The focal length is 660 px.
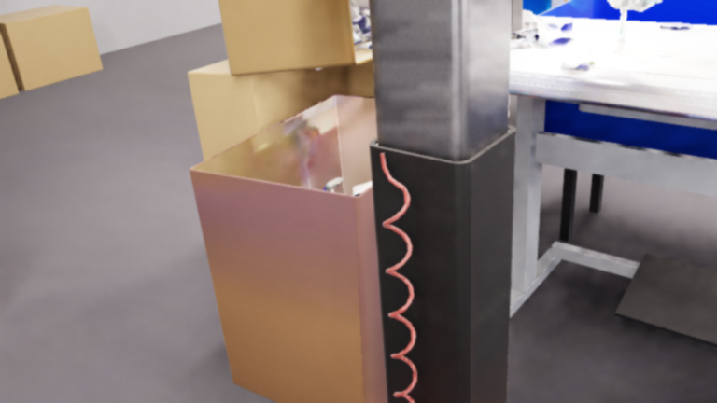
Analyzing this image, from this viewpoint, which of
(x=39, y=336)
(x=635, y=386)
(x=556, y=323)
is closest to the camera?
(x=635, y=386)

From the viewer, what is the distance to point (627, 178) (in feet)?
5.130

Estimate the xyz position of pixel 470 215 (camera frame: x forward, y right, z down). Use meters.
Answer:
(0.863, 0.146, 0.019)

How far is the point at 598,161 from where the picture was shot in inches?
62.68

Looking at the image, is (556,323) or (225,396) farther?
(556,323)

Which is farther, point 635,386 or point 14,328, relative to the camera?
point 14,328

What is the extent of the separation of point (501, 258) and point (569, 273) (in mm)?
1094

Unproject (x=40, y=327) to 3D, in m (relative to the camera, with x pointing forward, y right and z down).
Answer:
(1.925, -0.930, 0.370)

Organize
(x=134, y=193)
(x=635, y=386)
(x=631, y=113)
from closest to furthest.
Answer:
(x=631, y=113), (x=635, y=386), (x=134, y=193)

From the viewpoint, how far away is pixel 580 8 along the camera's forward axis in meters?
2.078

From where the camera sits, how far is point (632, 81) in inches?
47.26

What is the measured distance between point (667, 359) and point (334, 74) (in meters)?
1.121

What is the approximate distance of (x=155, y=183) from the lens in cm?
284.2

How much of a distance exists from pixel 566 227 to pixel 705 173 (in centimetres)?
70.3

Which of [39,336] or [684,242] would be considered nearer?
[39,336]

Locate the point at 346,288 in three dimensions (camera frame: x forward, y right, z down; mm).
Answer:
(1285, -23, 170)

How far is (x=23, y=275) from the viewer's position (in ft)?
7.243

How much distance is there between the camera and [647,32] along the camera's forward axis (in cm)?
153.6

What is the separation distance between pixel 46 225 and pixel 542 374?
193.6cm

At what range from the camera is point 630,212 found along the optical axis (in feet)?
7.539

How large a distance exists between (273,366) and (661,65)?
3.427ft

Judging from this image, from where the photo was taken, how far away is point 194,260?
2.214m

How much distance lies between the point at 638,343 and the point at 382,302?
960 millimetres
